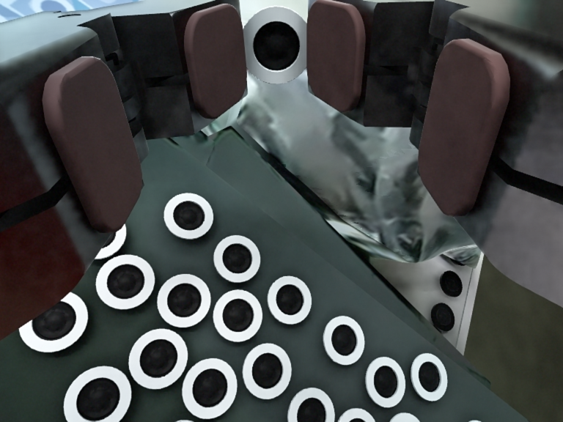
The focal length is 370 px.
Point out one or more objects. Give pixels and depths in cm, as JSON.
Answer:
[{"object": "black disc", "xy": [446, 323], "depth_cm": 32.4}]

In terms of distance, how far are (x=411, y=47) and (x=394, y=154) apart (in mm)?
150

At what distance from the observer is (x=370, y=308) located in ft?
0.766

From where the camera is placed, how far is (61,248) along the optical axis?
59 mm

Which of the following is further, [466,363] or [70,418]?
[466,363]

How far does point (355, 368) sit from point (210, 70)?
7.27 inches

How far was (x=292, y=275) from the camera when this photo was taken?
22.2 cm

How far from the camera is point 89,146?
61 millimetres

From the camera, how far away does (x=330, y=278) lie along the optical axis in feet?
0.756

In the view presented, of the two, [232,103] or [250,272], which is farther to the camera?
[250,272]

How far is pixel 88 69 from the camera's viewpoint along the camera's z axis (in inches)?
2.42

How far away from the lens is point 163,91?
102 mm

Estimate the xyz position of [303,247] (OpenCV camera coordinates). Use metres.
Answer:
(0.014, 0.023, 0.230)

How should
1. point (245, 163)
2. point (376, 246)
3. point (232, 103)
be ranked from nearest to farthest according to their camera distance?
point (232, 103) < point (245, 163) < point (376, 246)

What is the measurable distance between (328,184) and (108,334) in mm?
164

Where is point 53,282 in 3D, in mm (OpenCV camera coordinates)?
(-37, 12, 60)

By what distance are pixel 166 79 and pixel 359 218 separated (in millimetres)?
189

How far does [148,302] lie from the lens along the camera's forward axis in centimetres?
18.8
